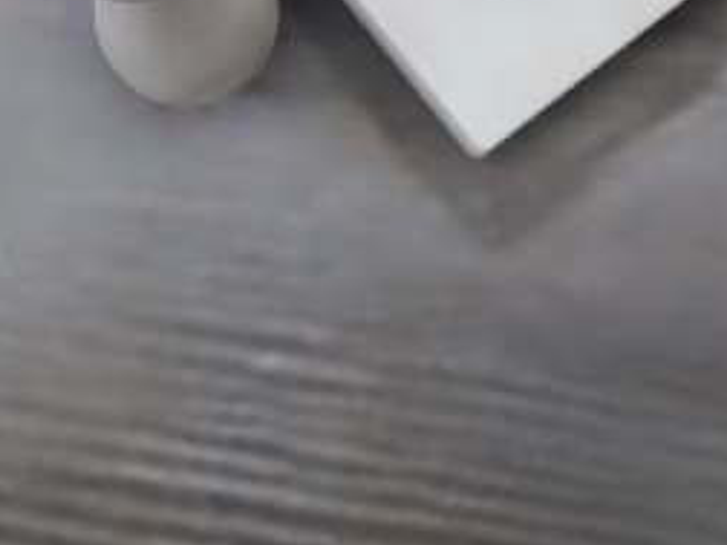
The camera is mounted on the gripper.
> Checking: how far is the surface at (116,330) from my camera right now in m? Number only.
0.165
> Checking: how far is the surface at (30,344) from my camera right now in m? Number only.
0.164
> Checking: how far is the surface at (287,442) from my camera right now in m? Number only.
0.165
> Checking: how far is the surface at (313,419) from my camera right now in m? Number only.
0.165
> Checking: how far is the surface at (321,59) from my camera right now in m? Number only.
0.166
